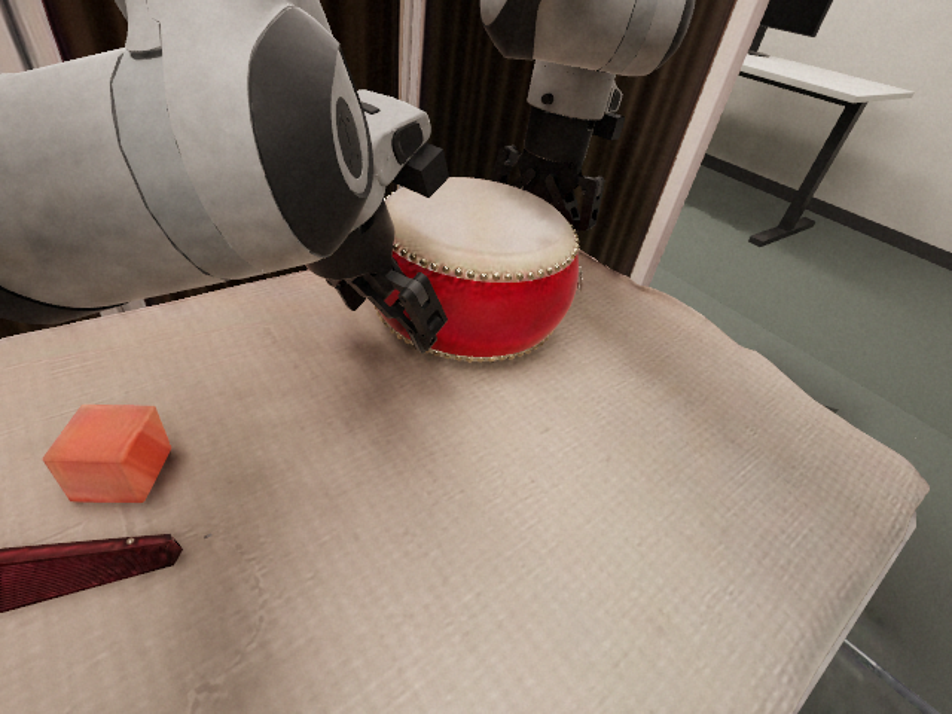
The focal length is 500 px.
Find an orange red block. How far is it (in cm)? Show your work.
Pixel: (113, 470)
Opposite edges: (106, 404), (106, 502)
Apparent span = 502 - 404 = 98 px
True span ≈ 7.0 cm
Distance from the camera = focal length × true span / apparent span = 500 × 7.0 / 98 = 35.7 cm
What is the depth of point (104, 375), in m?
0.449
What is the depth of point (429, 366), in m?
0.519
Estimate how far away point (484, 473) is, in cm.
42.4
